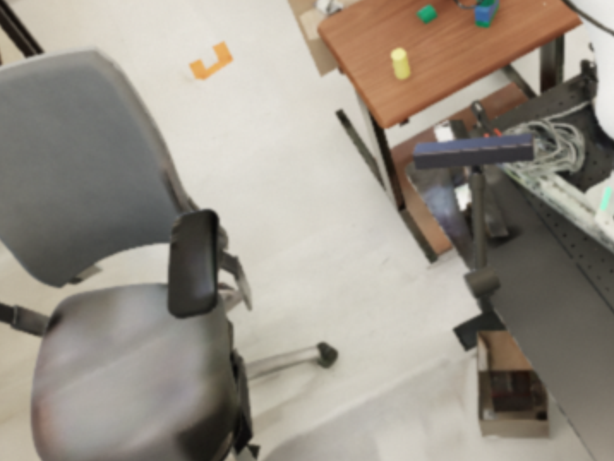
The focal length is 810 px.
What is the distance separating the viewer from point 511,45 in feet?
5.483

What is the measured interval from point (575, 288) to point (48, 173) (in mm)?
1070

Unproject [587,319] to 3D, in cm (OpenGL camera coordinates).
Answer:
(47.5, -15.3, -138.0)

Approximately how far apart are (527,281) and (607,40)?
1.625 feet

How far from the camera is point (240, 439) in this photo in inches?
67.74

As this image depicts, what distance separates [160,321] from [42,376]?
291 mm

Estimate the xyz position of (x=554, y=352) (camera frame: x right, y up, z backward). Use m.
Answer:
(0.417, -0.207, -1.365)

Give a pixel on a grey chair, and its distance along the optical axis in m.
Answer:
(131, 383), 1.732 m

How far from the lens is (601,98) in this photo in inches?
43.49

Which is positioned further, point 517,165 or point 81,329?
point 81,329

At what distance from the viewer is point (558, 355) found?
1360mm

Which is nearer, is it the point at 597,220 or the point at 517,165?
the point at 597,220

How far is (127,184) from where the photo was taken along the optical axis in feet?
5.592

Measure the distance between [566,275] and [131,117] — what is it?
0.852 metres

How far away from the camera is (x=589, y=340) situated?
4.463 ft

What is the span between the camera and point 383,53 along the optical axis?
175.1 cm

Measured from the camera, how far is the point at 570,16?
1669 mm

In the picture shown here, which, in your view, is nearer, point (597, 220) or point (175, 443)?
point (597, 220)
